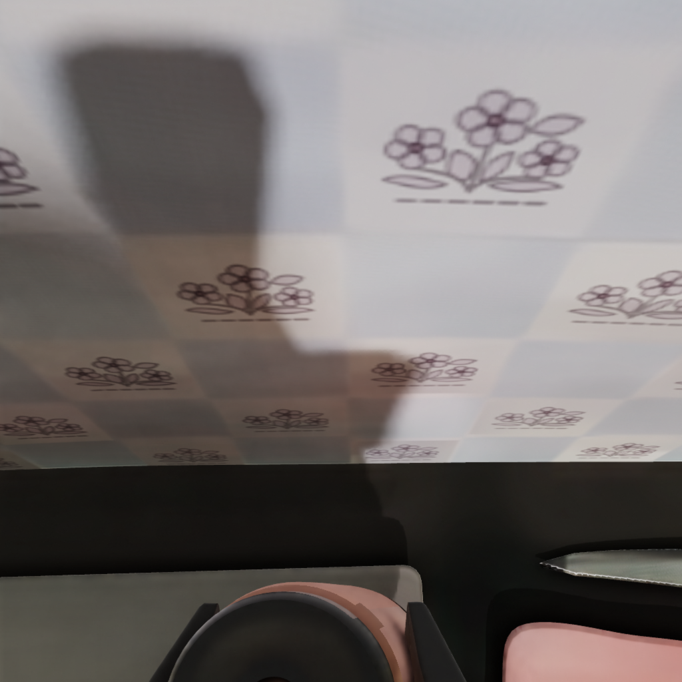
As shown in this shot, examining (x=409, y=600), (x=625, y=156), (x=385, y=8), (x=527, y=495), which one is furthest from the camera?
(x=527, y=495)

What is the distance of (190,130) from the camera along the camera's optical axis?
92 mm

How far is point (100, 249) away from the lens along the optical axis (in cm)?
12.0

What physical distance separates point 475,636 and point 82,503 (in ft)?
0.552

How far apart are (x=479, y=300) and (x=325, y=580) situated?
5.47 inches

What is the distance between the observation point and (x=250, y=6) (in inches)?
2.92

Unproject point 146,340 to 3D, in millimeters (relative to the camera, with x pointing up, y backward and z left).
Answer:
(0, -157, 49)

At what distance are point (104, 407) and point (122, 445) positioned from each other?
0.138 feet

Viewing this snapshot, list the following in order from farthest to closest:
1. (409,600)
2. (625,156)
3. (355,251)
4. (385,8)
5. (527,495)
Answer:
(527,495), (409,600), (355,251), (625,156), (385,8)

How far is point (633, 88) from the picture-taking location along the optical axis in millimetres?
83

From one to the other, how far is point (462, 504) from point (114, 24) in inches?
8.87

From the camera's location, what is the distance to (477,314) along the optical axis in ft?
0.469

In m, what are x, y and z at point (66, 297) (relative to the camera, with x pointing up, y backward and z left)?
(0.010, -0.137, 0.061)

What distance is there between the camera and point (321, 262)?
12.4 centimetres

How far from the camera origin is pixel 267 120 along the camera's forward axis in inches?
3.56

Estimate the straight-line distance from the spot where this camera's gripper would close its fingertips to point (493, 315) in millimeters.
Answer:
76

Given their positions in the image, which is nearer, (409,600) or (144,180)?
(144,180)

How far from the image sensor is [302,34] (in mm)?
78

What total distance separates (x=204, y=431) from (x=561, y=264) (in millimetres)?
147

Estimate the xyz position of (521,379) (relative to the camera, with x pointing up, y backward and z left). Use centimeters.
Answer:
(-1.1, -17.9, -5.2)

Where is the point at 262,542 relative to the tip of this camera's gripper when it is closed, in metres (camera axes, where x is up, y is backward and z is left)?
(-0.028, -0.134, 0.027)

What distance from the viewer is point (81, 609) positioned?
0.227 meters

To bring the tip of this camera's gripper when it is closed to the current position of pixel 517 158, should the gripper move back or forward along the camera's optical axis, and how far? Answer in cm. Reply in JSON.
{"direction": "back", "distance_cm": 2.4}

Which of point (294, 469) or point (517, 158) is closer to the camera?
point (517, 158)

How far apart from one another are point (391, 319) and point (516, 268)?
3.3 centimetres

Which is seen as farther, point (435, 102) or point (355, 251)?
point (355, 251)

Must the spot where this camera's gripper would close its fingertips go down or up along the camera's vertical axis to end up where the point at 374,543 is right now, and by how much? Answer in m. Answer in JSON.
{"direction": "down", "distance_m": 0.028}
